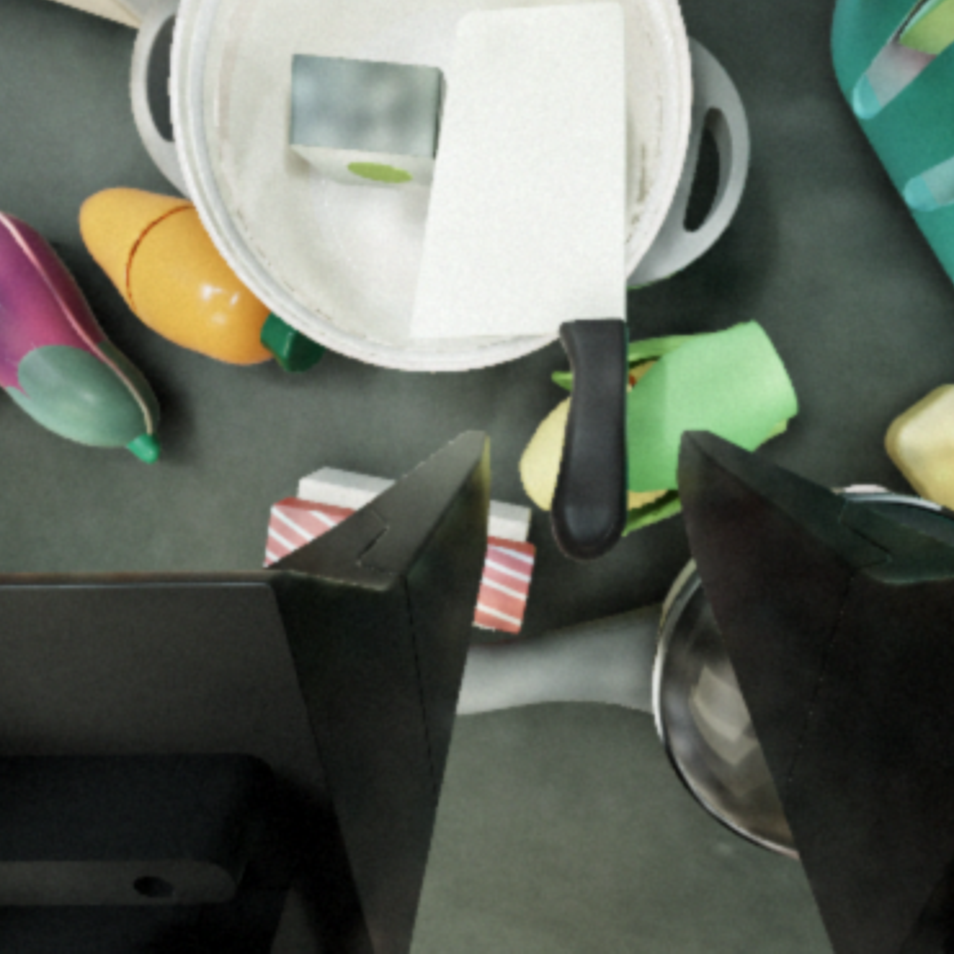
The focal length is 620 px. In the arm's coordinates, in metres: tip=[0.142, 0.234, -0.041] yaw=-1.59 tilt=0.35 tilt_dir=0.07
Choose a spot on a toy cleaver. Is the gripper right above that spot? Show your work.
Toy cleaver: pixel (516, 104)
Going straight down, the gripper lands at: (578, 443)
Offset right in the picture ≈ -0.013 m
Offset up in the picture ≈ 0.078 m
Picture right, in the arm's axes = (cos(yaw), sin(yaw)) = (cos(-1.59), sin(-1.59)) = (-0.019, -1.000)
Picture up, in the arm's axes = (-sin(yaw), cos(yaw)) = (1.000, -0.019)
Move = offset right · picture right + offset up · picture up = -0.013 · (-0.019, -1.000) + 0.078 · (1.000, -0.019) = (0.078, 0.012) m
Goal = tip + move = (0.142, 0.234) + (0.078, 0.012) = (0.220, 0.246) m
Length of the move = √(0.078² + 0.012²) = 0.079 m
Lined up (within 0.02 m)? 0.079 ≥ 0.02, so no
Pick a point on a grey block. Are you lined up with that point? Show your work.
Grey block: pixel (346, 99)
Going straight down, the gripper lands at: (578, 443)
Offset right in the picture ≈ -0.057 m
Offset up in the picture ≈ 0.083 m
Picture right, in the arm's axes = (cos(yaw), sin(yaw)) = (cos(-1.59), sin(-1.59)) = (-0.019, -1.000)
Picture up, in the arm's axes = (-sin(yaw), cos(yaw)) = (1.000, -0.019)
Move = offset right · picture right + offset up · picture up = -0.057 · (-0.019, -1.000) + 0.083 · (1.000, -0.019) = (0.084, 0.055) m
Goal = tip + move = (0.142, 0.234) + (0.084, 0.055) = (0.226, 0.289) m
Length of the move = √(0.084² + 0.055²) = 0.100 m
Lined up (within 0.02 m)? 0.100 ≥ 0.02, so no
